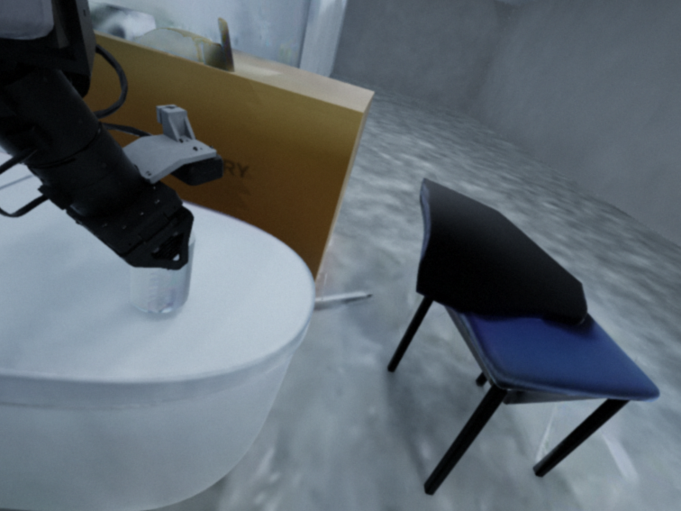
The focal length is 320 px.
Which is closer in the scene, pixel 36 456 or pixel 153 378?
pixel 153 378

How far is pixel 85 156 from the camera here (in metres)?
0.215

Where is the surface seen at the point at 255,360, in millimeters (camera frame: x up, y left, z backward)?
(-127, 105, -385)

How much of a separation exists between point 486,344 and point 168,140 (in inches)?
23.54

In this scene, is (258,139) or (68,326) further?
(258,139)

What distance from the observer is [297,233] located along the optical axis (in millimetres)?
1029

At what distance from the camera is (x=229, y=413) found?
42.2cm

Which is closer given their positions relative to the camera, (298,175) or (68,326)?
(68,326)

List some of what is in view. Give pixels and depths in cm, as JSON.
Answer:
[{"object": "cylinder", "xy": [173, 294], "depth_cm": 35.5}, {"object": "blue chair", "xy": [529, 365], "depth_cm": 58.2}]

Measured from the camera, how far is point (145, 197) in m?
0.265

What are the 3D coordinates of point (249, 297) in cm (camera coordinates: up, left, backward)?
(-6.1, 13.3, -45.6)

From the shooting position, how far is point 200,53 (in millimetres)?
804

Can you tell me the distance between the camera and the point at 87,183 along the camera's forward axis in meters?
0.227

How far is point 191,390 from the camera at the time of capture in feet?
1.181

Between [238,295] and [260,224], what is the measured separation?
59.7 centimetres

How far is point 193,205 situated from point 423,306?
621 millimetres

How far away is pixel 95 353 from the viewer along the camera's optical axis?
12.72 inches

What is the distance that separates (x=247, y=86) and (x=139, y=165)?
63.2 centimetres
